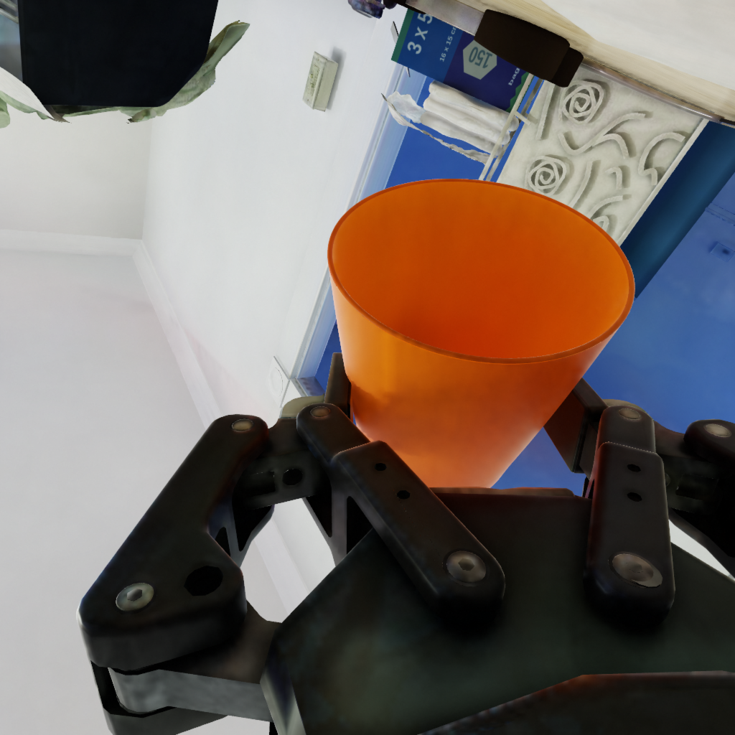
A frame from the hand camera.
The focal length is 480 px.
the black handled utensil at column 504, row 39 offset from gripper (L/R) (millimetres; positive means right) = +87
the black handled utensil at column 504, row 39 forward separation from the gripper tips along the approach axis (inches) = 12
